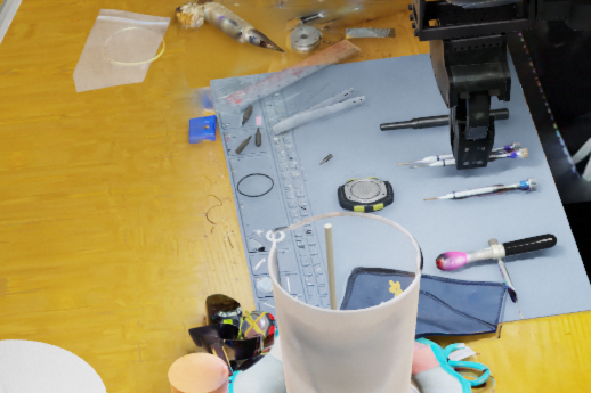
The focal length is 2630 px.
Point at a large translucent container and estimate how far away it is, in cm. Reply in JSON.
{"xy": [364, 343], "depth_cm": 199.9}
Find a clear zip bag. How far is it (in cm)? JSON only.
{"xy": [126, 55], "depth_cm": 249.5}
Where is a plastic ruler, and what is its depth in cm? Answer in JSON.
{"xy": [332, 51], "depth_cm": 249.2}
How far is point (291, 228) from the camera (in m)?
2.052
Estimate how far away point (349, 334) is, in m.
1.989
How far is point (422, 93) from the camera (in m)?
2.442
